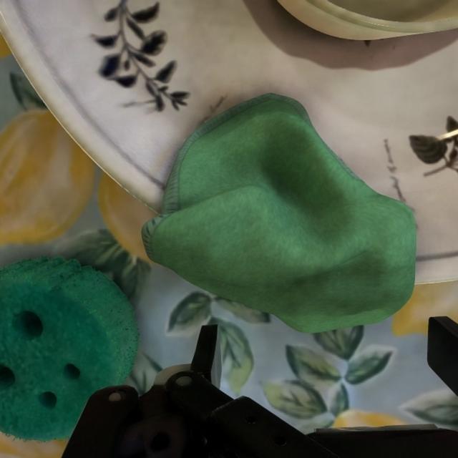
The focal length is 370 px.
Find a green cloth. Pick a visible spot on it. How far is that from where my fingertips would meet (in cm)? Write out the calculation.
Where the fingertips would meet: at (315, 330), depth: about 16.6 cm
Green cloth: at (305, 229), depth: about 14.6 cm
Forward = object depth - fingertip depth = 14.6 - 16.6 = -2.0 cm
Right of the fingertips: about -0.8 cm
Down from the fingertips: about -4.5 cm
Distance = sqrt(forward^2 + right^2 + down^2) = sqrt((-2.0)^2 + (-0.8)^2 + (-4.5)^2) = 5.0 cm
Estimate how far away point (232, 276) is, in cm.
14.0
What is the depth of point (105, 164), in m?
0.145
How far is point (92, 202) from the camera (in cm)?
22.1
